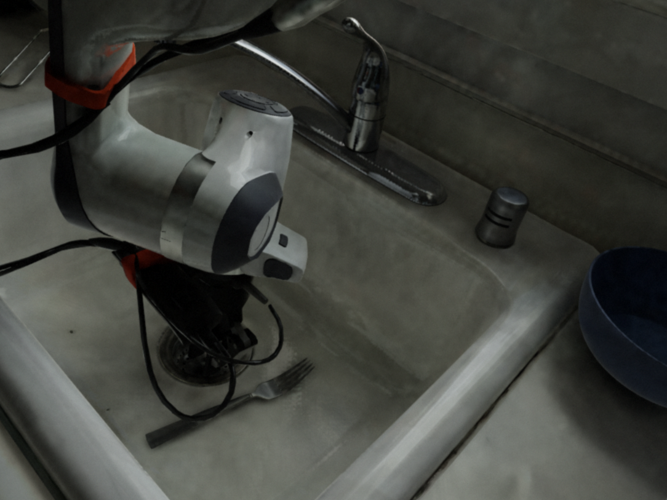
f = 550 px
the fork @ (266, 393) depth from viewpoint: 64 centimetres
camera range to the air gap cap @ (499, 203): 57 centimetres
line length the spot at (399, 339) to the fork @ (266, 393): 17 centimetres
deeper of the spot at (386, 470) and the spot at (399, 339): The spot at (399, 339)
camera depth of the spot at (419, 232): 61 centimetres
distance from camera to the faucet spout @ (268, 56): 59 centimetres
the spot at (95, 19) depth (from camera): 31 centimetres
the spot at (255, 102) camera distance: 48 centimetres
